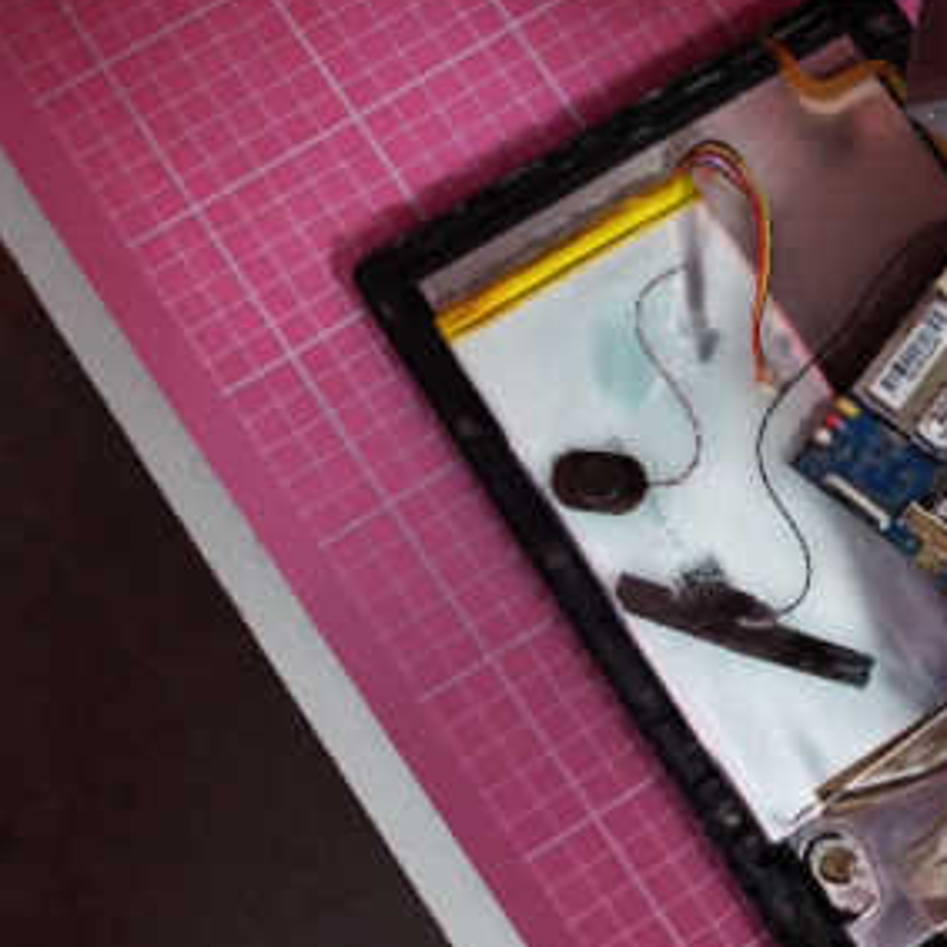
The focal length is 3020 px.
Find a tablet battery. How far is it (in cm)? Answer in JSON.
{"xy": [553, 403], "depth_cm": 80.2}
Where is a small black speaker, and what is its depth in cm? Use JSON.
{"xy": [593, 473], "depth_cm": 79.1}
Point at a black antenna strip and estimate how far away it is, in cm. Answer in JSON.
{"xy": [724, 614], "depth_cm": 78.4}
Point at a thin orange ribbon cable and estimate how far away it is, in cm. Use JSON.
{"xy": [784, 58], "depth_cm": 83.5}
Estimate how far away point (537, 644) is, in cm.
79.2
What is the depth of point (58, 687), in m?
1.117
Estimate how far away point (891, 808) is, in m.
0.778
